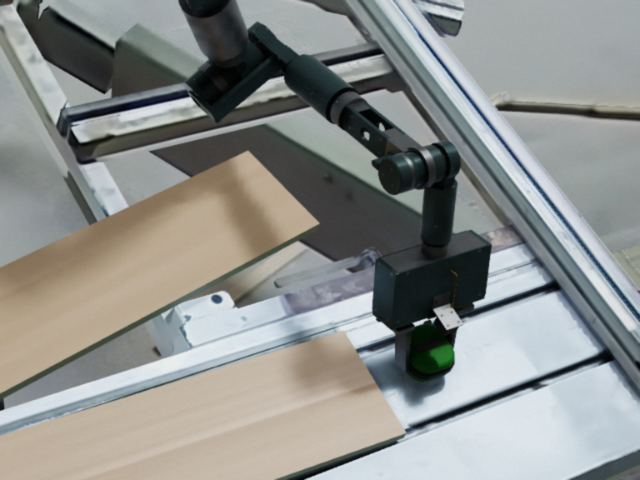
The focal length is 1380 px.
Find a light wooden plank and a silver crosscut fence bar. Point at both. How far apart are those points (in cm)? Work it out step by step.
Light wooden plank: at (261, 217), depth ~ 190.5 cm
Silver crosscut fence bar: at (577, 254), depth ~ 195.1 cm
Difference in the image plane ~ 44.8 cm
Depth difference = 195.1 - 190.5 = 4.6 cm
Straight-line distance = sqrt(difference in the image plane**2 + depth difference**2) = sqrt(44.8**2 + 4.6**2) = 45.0 cm
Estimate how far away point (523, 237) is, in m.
2.03
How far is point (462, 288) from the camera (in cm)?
176.4
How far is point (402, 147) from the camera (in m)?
1.65
